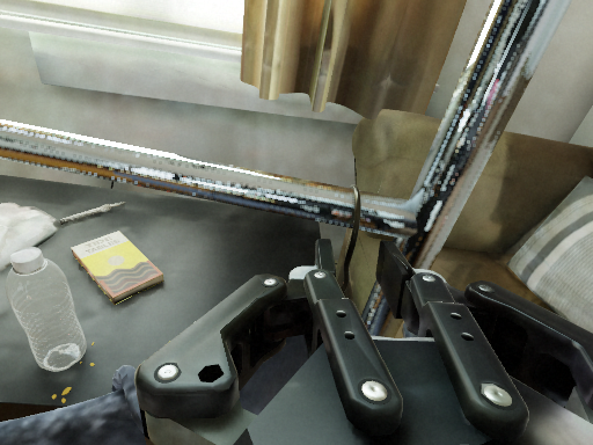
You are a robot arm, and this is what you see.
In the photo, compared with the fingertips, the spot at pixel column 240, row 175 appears higher.
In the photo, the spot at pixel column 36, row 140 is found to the left of the gripper.
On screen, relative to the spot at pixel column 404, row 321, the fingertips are higher.
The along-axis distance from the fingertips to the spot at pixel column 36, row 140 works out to 0.012 metres.
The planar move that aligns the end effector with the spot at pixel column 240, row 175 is 0.057 metres to the left and 0.041 metres up.
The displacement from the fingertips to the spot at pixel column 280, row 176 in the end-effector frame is 0.037 metres to the left, 0.039 metres up and 0.012 metres forward.
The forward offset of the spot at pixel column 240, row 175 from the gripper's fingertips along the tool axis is 0.009 metres.
